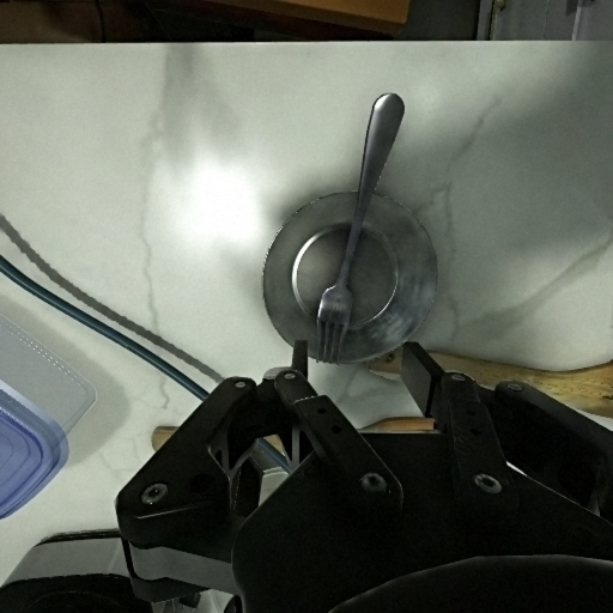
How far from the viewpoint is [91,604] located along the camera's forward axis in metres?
0.28

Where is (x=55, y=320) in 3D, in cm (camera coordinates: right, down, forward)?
(-20.8, 1.1, 25.3)

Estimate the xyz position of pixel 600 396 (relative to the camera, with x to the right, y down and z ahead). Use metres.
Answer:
(0.287, 0.088, 0.297)

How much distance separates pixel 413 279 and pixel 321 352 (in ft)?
0.31

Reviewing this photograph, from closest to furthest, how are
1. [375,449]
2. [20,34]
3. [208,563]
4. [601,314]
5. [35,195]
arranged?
[208,563], [375,449], [35,195], [601,314], [20,34]

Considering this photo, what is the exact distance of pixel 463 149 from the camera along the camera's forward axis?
9.16 inches

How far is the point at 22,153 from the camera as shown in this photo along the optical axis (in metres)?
0.22

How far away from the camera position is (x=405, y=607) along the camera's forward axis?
0.106ft

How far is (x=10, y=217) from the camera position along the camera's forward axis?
228 mm

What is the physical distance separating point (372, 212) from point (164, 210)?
0.16 metres

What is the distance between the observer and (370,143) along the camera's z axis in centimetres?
19.3

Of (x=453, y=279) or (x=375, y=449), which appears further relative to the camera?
(x=453, y=279)

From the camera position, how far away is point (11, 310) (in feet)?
0.81

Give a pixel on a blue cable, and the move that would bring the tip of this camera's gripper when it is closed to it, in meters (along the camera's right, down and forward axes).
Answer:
(95, 325), offset (-0.184, -0.013, 0.060)

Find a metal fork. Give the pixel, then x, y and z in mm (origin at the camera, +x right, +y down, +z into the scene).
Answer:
[392, 104], at (51, -120, 182)

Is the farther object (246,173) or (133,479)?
(246,173)

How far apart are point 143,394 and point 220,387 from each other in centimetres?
21.0

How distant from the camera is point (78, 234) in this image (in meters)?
0.23

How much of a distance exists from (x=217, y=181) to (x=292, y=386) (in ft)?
0.60
